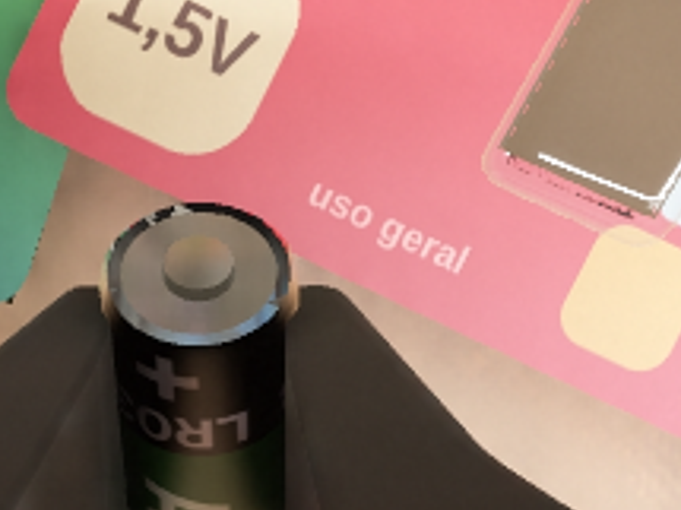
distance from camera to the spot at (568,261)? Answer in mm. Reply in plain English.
The depth is 209 mm.

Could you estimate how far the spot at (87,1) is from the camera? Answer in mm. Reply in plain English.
It's roughly 206 mm from the lens.

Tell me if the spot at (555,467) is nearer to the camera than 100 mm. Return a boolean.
false

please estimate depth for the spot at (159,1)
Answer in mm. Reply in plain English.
Somewhere near 206 mm.

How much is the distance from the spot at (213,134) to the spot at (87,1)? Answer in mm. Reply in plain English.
It's about 17 mm.

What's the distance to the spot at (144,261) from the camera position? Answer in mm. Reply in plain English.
Approximately 114 mm.

